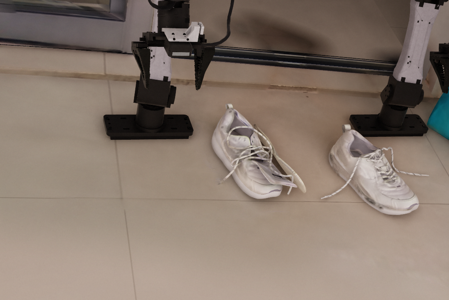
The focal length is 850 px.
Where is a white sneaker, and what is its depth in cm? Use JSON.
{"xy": [347, 151], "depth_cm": 193.7}
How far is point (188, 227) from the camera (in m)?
1.72
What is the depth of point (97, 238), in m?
1.65
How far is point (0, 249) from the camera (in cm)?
157.3
